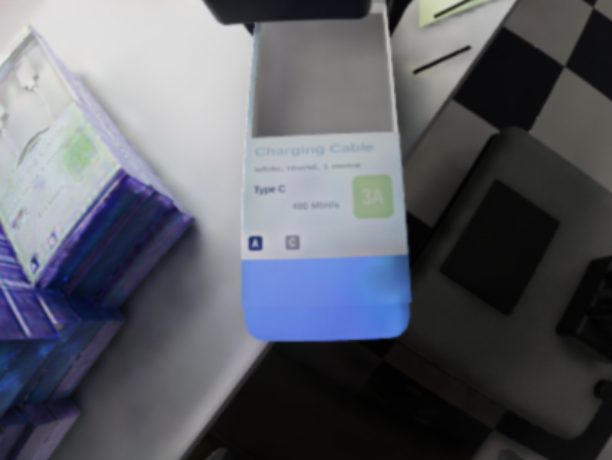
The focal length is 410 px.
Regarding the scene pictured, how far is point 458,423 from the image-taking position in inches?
31.50

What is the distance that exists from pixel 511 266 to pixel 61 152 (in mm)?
675

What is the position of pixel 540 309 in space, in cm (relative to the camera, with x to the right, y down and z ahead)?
(40.3, 15.0, 63.0)

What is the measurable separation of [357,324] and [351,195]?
0.05 meters

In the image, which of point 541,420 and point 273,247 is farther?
point 541,420

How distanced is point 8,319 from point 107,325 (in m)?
0.08

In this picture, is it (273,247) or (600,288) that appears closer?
(273,247)

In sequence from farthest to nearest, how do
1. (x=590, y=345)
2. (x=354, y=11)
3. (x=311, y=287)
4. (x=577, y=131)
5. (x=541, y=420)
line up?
(x=577, y=131), (x=541, y=420), (x=590, y=345), (x=311, y=287), (x=354, y=11)

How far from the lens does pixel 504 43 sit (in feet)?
3.04

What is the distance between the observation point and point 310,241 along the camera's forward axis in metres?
0.17

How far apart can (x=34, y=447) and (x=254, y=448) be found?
31.0cm

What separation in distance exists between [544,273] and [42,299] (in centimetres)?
72.2

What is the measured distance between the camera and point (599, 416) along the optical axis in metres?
0.74

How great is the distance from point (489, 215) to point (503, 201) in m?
0.04

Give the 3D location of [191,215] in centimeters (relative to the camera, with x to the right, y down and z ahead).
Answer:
(-6.2, -0.7, 21.8)

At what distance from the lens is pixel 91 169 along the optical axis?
0.16m

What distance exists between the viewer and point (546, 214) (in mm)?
648

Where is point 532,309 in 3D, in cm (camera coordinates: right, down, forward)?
(38.9, 14.9, 63.3)

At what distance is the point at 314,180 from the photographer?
0.18m

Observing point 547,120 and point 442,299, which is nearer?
point 442,299

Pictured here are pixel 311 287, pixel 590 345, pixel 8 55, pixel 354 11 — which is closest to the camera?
pixel 354 11

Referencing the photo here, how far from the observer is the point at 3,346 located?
0.395 feet

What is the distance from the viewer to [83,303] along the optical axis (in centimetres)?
19.0
